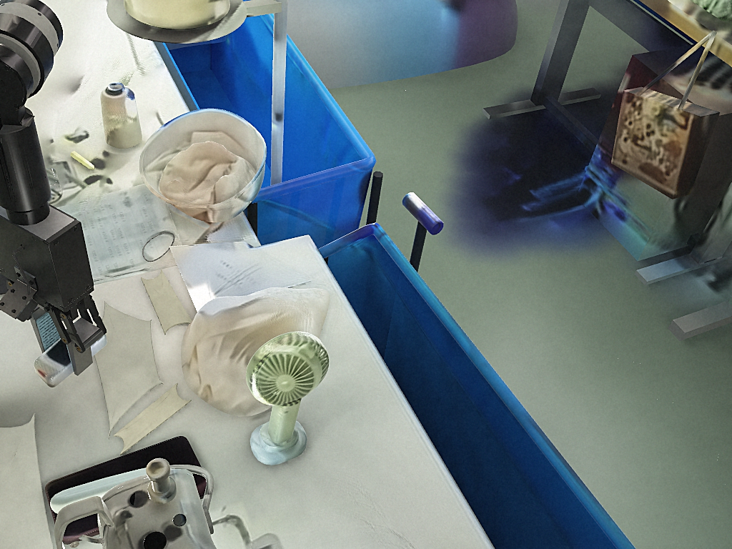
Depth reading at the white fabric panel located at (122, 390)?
Roughly 88.5 cm from the viewpoint.
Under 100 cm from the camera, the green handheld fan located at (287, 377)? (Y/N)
Y
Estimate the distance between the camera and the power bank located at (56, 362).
Close to 84.0 cm.
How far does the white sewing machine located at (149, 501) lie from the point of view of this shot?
It's roughly 56.7 cm from the lens.
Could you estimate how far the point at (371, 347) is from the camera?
Looks like 97.4 cm.
